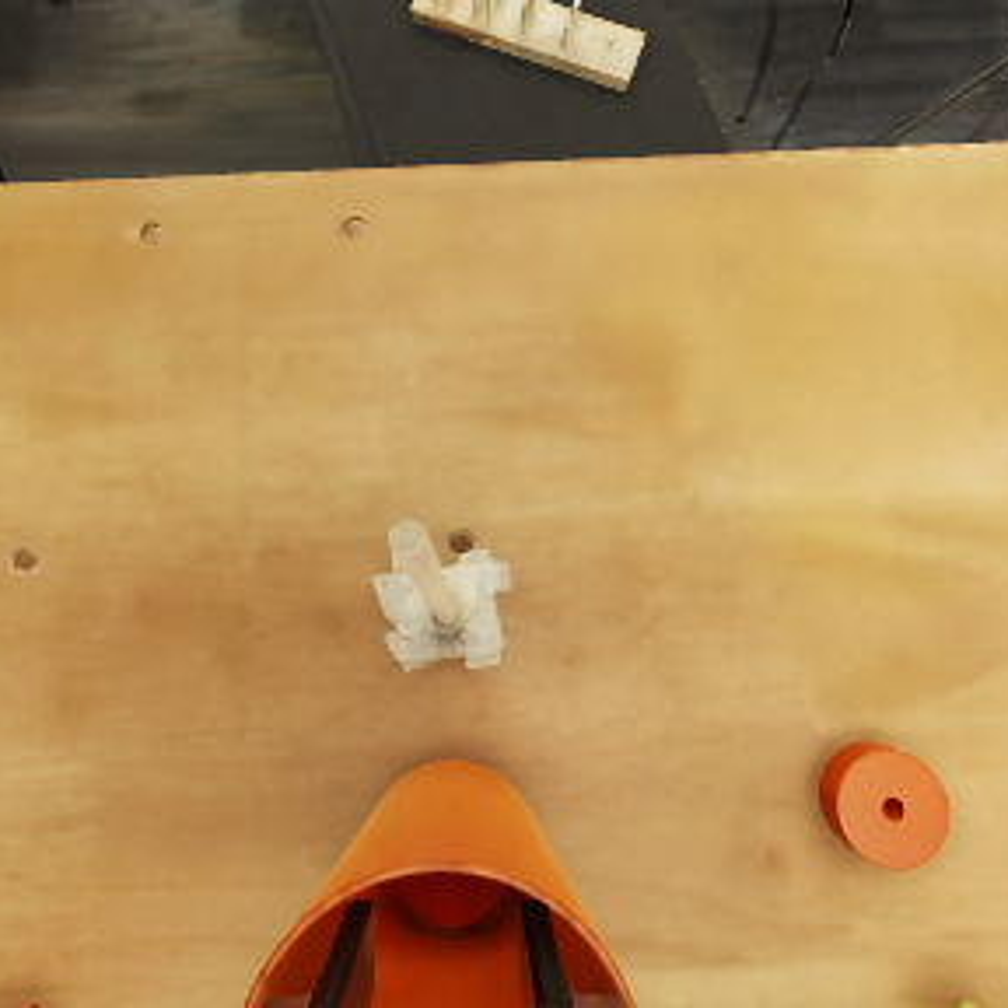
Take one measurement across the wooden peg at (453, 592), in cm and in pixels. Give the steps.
Actual span: about 4.4 cm
Edges: (378, 596), (500, 590)
Apparent span = sqrt((500 - 378)^2 + (596 - 590)^2) = 122 px
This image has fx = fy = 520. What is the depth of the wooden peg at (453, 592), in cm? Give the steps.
Distance from the camera = focal length * actual span / apparent span = 520 * 4.4 / 122 = 18.8 cm
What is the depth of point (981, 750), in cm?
18.0
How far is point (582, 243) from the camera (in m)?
0.206
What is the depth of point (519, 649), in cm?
18.5
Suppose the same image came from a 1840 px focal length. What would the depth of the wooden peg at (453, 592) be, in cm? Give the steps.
Distance from the camera = focal length * actual span / apparent span = 1840 * 4.4 / 122 = 66.4 cm
